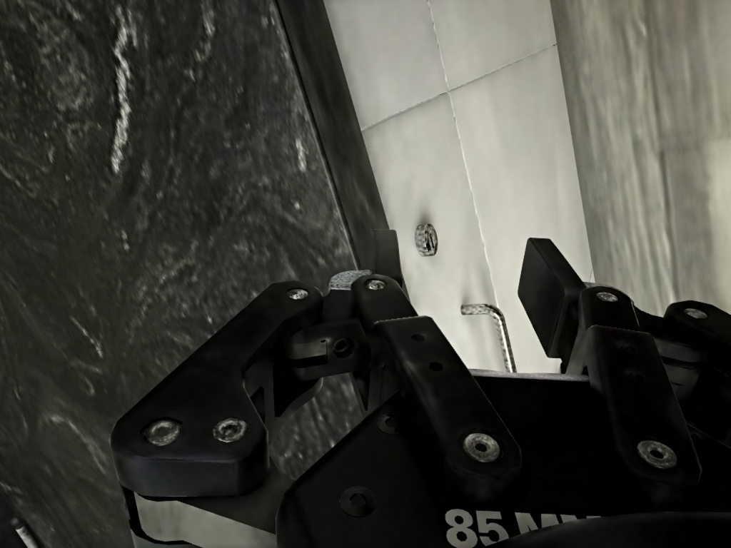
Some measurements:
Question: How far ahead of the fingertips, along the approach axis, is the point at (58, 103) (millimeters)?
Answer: Approx. 143 mm.

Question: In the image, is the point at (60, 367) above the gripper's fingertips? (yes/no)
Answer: No.

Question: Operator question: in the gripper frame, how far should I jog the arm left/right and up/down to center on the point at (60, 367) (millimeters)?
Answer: 282 mm to the left; 184 mm down.

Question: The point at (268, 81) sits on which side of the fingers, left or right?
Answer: Left.

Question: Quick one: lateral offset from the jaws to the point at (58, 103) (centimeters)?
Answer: 20.6 cm to the left.

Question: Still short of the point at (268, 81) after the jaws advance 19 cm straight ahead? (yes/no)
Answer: No.

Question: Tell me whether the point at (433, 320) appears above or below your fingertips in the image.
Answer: Below.

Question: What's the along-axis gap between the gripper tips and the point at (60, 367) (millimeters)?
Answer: Approx. 184 mm.

